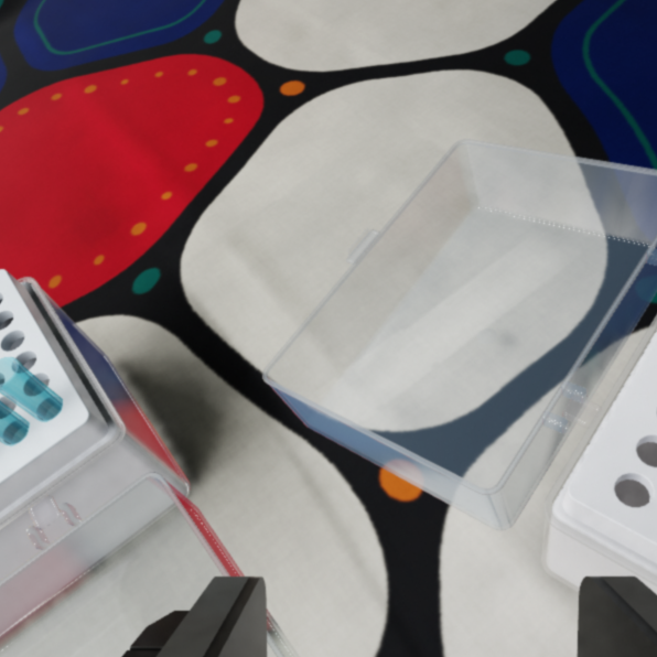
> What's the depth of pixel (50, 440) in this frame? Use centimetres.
17.1 cm
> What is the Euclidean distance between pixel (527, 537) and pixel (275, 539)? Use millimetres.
81 mm
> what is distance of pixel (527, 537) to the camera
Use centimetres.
18.1 cm
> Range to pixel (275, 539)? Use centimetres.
20.1 cm
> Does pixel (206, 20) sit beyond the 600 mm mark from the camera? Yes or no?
No
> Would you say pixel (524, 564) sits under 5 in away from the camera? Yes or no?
No
